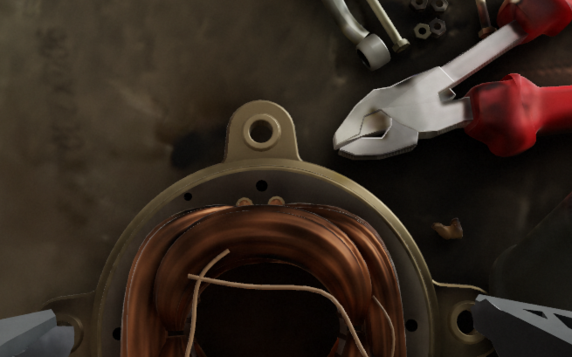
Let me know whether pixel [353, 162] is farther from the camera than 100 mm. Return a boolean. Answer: True
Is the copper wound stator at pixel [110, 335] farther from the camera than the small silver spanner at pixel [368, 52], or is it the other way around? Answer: The small silver spanner.
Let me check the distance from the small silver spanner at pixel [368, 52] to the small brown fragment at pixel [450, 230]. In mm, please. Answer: 70 mm.
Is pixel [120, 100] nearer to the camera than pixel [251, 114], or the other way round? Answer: Pixel [251, 114].
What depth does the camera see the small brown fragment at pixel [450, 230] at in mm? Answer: 223 mm.
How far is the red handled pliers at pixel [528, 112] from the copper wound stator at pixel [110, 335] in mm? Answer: 151 mm.
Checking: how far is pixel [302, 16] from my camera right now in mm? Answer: 243 mm.
